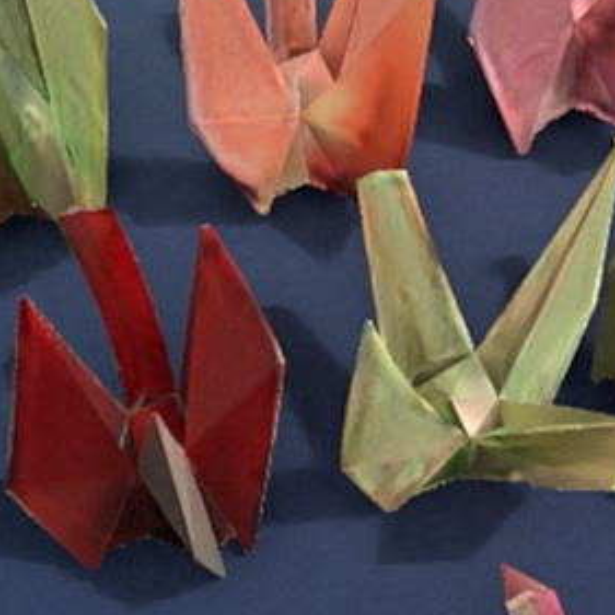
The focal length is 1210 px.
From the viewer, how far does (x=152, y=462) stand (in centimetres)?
13.9

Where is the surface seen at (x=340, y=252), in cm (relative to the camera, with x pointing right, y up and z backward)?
(0.6, 0.9, -21.2)

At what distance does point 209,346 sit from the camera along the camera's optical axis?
0.14 meters

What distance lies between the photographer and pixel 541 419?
0.15 meters

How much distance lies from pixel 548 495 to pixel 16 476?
0.09 meters

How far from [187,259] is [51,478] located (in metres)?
0.07

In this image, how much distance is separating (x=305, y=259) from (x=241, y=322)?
6.5cm

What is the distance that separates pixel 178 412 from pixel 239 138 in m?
0.05

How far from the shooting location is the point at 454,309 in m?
0.17

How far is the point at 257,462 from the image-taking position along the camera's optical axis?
172 millimetres

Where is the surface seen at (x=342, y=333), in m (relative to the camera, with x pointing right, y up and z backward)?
(0.006, -0.005, -0.205)

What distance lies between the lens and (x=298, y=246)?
0.696 feet

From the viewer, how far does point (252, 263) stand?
0.688 ft

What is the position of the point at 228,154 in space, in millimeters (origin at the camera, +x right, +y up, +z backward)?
(-12, 24, -191)

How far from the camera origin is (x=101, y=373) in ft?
0.65

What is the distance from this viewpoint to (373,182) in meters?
0.16

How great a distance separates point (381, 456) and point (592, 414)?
0.03 metres
